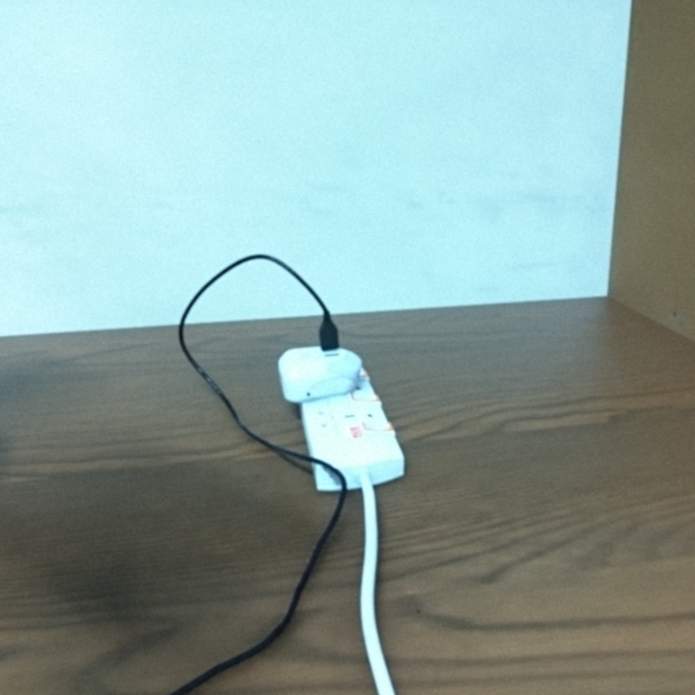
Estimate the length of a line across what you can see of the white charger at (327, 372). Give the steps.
Real size ≈ 6.8 cm
Edge pixels: (280, 377), (360, 369)
Apparent size = √((360 - 280)² + (377 - 369)²) = 80 px
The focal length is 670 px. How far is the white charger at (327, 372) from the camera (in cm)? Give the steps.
Distance = focal length · real size / apparent size = 670 · 6.8 / 80 = 57.0 cm
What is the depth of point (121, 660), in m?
0.347
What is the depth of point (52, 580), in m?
0.403
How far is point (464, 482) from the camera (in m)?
0.496
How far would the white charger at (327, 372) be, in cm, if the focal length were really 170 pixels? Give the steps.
Distance = focal length · real size / apparent size = 170 · 6.8 / 80 = 14.4 cm
